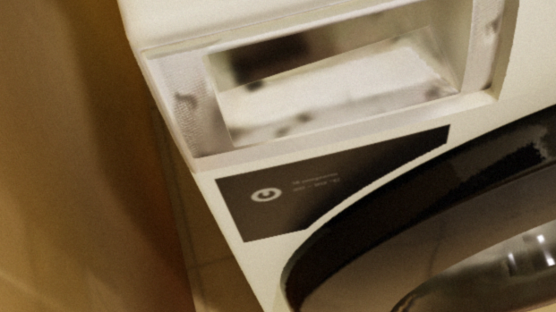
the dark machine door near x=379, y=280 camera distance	607 millimeters
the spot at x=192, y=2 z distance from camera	364 millimeters
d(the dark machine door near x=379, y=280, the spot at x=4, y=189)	295 millimeters
